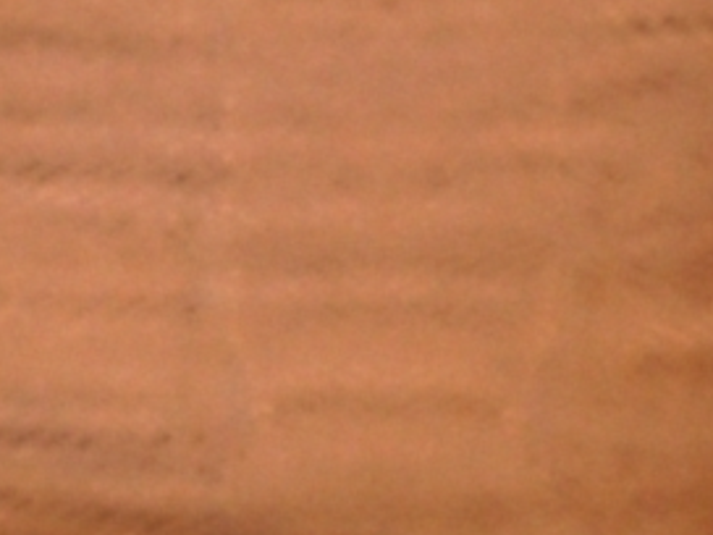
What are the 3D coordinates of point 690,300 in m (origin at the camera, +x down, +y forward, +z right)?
(0.002, 0.161, 0.025)

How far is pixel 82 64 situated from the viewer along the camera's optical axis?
0.567 ft

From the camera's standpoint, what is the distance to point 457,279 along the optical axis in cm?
16.5

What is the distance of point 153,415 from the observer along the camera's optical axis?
16.9cm

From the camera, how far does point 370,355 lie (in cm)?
16.6

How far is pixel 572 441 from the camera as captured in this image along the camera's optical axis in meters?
0.162

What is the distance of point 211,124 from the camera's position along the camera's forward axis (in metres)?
0.170

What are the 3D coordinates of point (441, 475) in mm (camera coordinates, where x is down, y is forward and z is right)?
(16, 164, 6)

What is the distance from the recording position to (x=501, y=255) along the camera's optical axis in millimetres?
165

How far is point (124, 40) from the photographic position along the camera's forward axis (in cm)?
17.2

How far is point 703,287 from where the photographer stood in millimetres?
161
